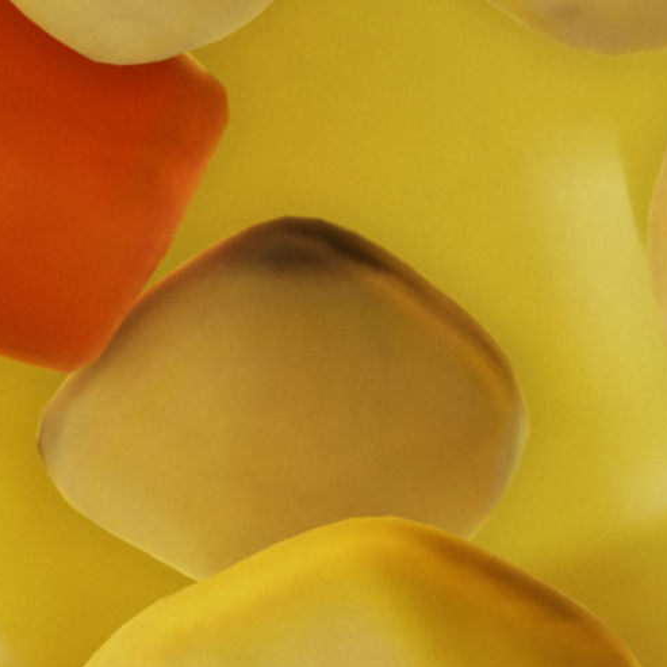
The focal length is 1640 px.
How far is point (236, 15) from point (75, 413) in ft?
0.139

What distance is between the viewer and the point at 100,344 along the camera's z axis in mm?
139

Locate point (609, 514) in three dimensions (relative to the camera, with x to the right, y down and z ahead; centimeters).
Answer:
(3.0, 1.9, 17.8)

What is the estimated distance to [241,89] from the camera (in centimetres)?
15.8

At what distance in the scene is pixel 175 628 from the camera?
0.307 feet

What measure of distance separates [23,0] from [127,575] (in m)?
0.082

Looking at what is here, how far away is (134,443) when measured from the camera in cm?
14.9

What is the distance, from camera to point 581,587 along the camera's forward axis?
18.1 cm

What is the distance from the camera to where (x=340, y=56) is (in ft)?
0.511

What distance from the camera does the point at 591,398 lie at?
17.2cm

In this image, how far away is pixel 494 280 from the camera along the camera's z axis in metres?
0.166

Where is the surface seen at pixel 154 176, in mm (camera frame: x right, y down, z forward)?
(-14, -13, 132)

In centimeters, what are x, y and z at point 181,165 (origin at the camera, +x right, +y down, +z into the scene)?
(-1.2, -1.4, 13.3)

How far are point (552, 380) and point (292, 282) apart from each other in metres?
0.038

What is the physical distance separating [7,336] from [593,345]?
0.206ft

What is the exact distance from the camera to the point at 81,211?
0.130m

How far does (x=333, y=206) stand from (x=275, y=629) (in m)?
0.077
